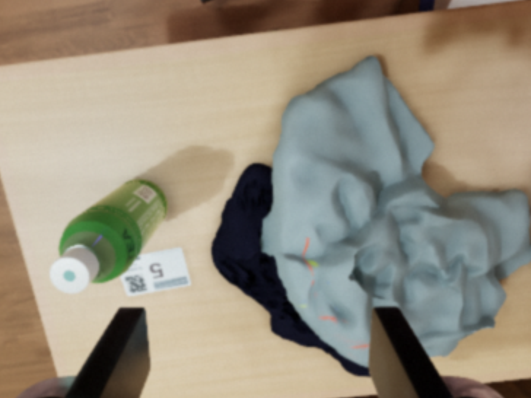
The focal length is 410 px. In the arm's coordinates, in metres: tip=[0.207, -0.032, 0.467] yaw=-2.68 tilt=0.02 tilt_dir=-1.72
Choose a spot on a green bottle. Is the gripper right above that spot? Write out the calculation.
Green bottle: at (111, 231)
Spot straight below the gripper: (256, 151)
Error right in the picture ≈ -0.122 m
Error up in the picture ≈ -0.045 m
Picture right, in the arm's axes = (cos(yaw), sin(yaw)) = (cos(-2.68), sin(-2.68)) = (-0.895, -0.445)
Picture up, in the arm's axes = (-sin(yaw), cos(yaw)) = (0.445, -0.895)
Move = error right × picture right + error up × picture up = -0.122 × (-0.895, -0.445) + (-0.045) × (0.445, -0.895) = (0.089, 0.095) m
Target = tip + move = (0.207, -0.032) + (0.089, 0.095) = (0.296, 0.063) m
Distance to move = √(0.089² + 0.095²) = 0.130 m
Lined up (within 0.02 m)? 0.130 ≥ 0.02, so no
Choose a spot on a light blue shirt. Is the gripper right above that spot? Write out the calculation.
Light blue shirt: at (353, 193)
Spot straight below the gripper: (256, 151)
Error right in the picture ≈ 0.102 m
Error up in the picture ≈ -0.034 m
Picture right, in the arm's axes = (cos(yaw), sin(yaw)) = (cos(-2.68), sin(-2.68)) = (-0.895, -0.445)
Picture up, in the arm's axes = (-sin(yaw), cos(yaw)) = (0.445, -0.895)
Move = error right × picture right + error up × picture up = 0.102 × (-0.895, -0.445) + (-0.034) × (0.445, -0.895) = (-0.106, -0.015) m
Target = tip + move = (0.207, -0.032) + (-0.106, -0.015) = (0.101, -0.047) m
Distance to move = √((-0.106)² + (-0.015)²) = 0.107 m
Lined up (within 0.02 m)? 0.107 ≥ 0.02, so no
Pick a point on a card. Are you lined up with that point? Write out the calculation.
Card: at (148, 270)
Spot straight below the gripper: (256, 151)
Error right in the picture ≈ -0.139 m
Error up in the picture ≈ -0.153 m
Picture right, in the arm's axes = (cos(yaw), sin(yaw)) = (cos(-2.68), sin(-2.68)) = (-0.895, -0.445)
Picture up, in the arm's axes = (-sin(yaw), cos(yaw)) = (0.445, -0.895)
Move = error right × picture right + error up × picture up = -0.139 × (-0.895, -0.445) + (-0.153) × (0.445, -0.895) = (0.056, 0.199) m
Target = tip + move = (0.207, -0.032) + (0.056, 0.199) = (0.263, 0.167) m
Distance to move = √(0.056² + 0.199²) = 0.207 m
Lined up (within 0.02 m)? 0.207 ≥ 0.02, so no
